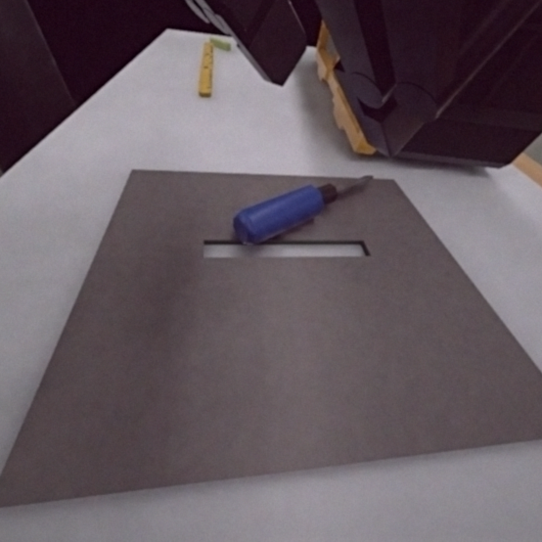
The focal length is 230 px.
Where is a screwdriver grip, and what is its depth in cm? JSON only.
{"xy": [269, 223], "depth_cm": 13.7}
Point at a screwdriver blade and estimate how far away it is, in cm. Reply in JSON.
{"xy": [329, 192], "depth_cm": 16.4}
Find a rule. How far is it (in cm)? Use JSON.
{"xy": [205, 63], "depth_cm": 36.9}
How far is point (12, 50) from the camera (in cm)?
24.8
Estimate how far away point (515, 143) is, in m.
0.215
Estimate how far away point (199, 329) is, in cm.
11.2
